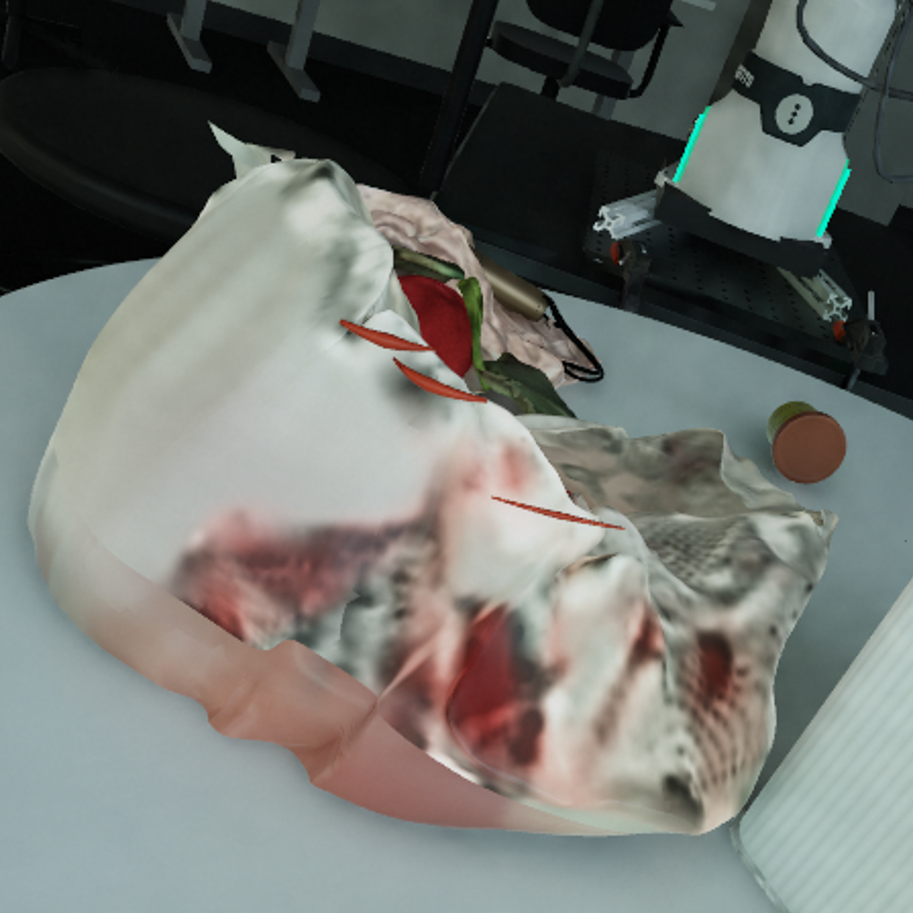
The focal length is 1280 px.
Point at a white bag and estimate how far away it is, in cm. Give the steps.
Location: (412, 565)
Edges: (103, 327), (755, 780)
Size in pixels = √((755 - 103)² + (780 - 327)²) = 794 px
Real size ≈ 32.1 cm
Distance from the camera = focal length × real size / size in pixels = 1280 × 32.1 / 794 = 51.7 cm
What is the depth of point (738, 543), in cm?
54.8
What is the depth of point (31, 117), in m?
1.587
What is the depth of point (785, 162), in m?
1.208
